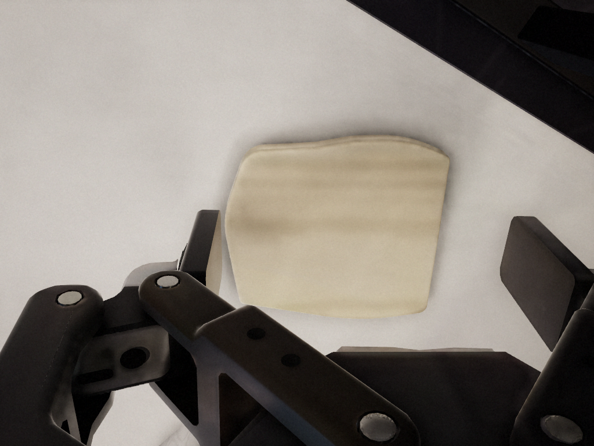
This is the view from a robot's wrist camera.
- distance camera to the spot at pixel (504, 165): 7 inches
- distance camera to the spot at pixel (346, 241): 7 inches
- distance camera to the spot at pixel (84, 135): 6 inches
